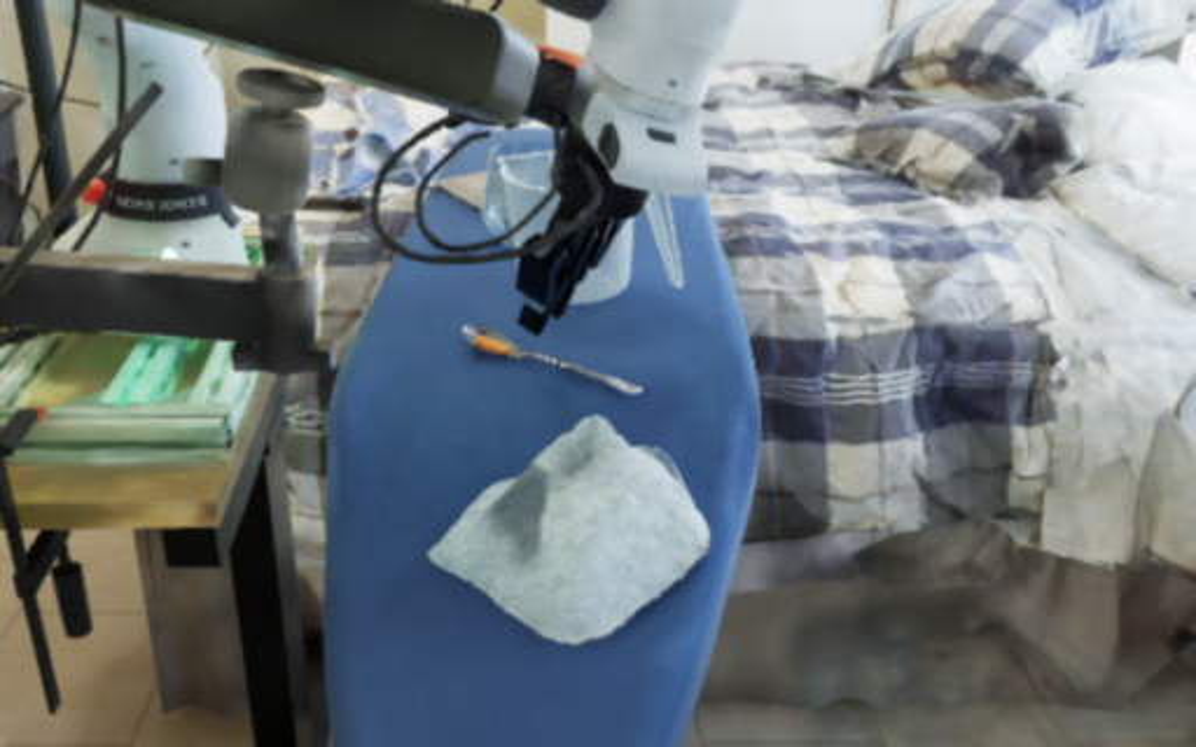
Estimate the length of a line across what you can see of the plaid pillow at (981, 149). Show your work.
Actual span ≈ 50.6 cm
Opposite edges: (817, 149), (1086, 149)
Span in pixels = 1086 - 817 = 269 px
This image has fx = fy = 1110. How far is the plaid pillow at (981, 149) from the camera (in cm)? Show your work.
Depth = focal length × actual span / span in pixels = 1110 × 50.6 / 269 = 208.8 cm
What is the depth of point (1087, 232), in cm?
187.8
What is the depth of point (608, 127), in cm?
72.6
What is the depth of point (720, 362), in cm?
91.8
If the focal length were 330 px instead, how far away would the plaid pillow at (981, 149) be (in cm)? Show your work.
Depth = focal length × actual span / span in pixels = 330 × 50.6 / 269 = 62.1 cm
